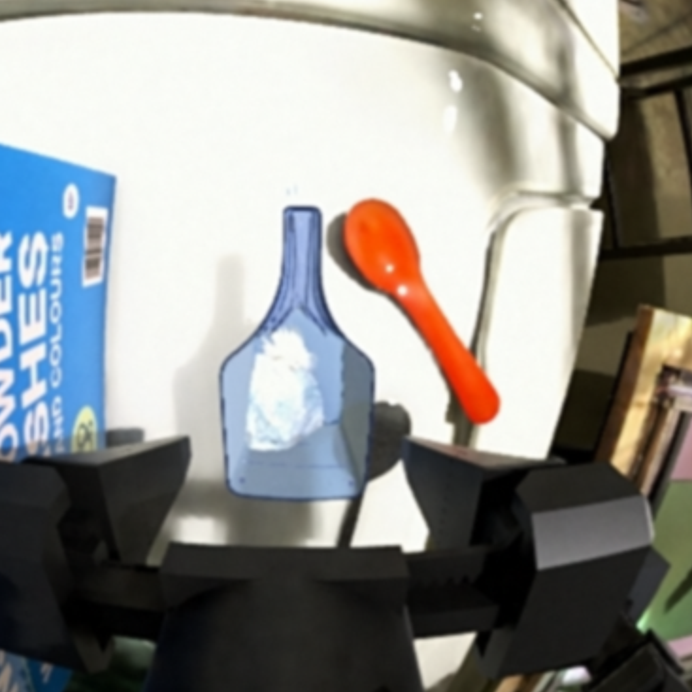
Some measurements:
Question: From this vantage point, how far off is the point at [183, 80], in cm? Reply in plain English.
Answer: It's 22.8 centimetres away.

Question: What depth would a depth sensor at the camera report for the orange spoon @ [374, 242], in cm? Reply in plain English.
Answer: Around 25.2 centimetres.

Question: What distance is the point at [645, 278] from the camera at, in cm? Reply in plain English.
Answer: Approximately 122.1 centimetres.

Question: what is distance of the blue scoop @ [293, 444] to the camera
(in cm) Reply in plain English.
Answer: Roughly 25.2 centimetres.

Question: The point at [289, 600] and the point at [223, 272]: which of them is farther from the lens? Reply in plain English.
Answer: My answer is the point at [223, 272].

